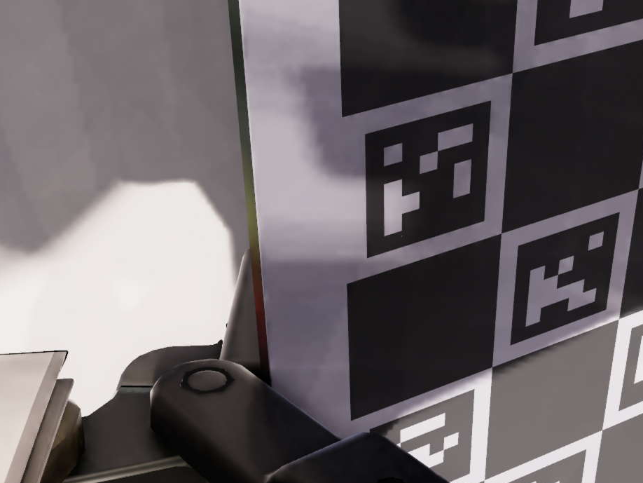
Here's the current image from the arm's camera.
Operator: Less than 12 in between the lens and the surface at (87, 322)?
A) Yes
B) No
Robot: A
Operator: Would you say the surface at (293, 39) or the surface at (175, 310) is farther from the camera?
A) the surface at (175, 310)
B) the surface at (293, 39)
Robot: A
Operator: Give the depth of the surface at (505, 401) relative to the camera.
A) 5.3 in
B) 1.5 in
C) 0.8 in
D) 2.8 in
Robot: A
